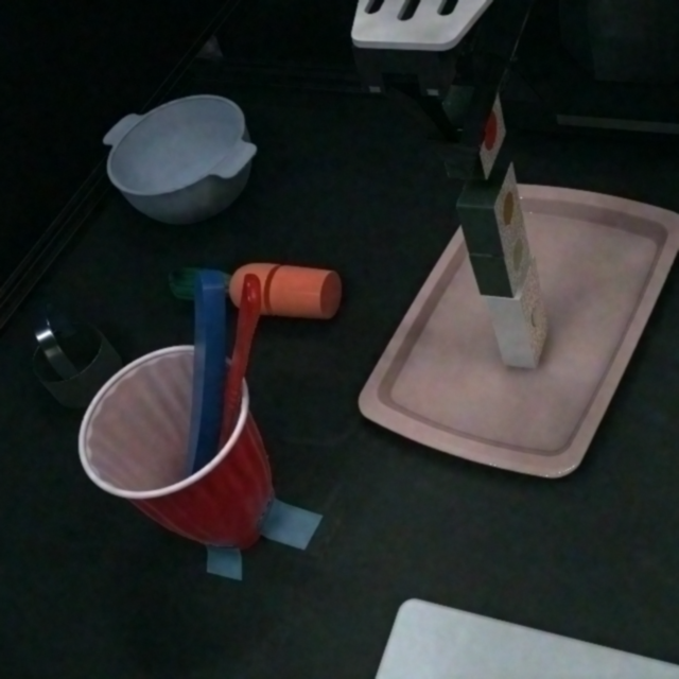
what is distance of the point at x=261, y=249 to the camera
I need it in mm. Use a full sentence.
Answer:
The estimated depth of the point at x=261, y=249 from the camera is 756 mm.
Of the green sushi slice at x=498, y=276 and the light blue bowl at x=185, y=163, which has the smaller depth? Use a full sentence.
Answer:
Looking at the green sushi slice at x=498, y=276 and the light blue bowl at x=185, y=163, what sits nearer the lens is the green sushi slice.
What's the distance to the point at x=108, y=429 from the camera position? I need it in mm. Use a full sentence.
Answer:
The z-distance from the camera to the point at x=108, y=429 is 558 mm.
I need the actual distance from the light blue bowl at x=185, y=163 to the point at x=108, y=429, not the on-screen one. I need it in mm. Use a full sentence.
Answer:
The point at x=108, y=429 lies at a distance from the light blue bowl at x=185, y=163 of about 359 mm.
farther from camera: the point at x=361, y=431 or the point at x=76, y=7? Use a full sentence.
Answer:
Of the point at x=361, y=431 and the point at x=76, y=7, the one farther from the camera is the point at x=76, y=7.
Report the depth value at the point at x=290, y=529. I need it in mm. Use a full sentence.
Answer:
Measured from the camera, the point at x=290, y=529 is 591 mm away.
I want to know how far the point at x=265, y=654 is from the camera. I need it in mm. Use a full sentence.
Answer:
The distance from the camera to the point at x=265, y=654 is 546 mm.
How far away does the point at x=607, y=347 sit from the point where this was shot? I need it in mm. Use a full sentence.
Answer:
The distance from the camera to the point at x=607, y=347 comes out to 601 mm.
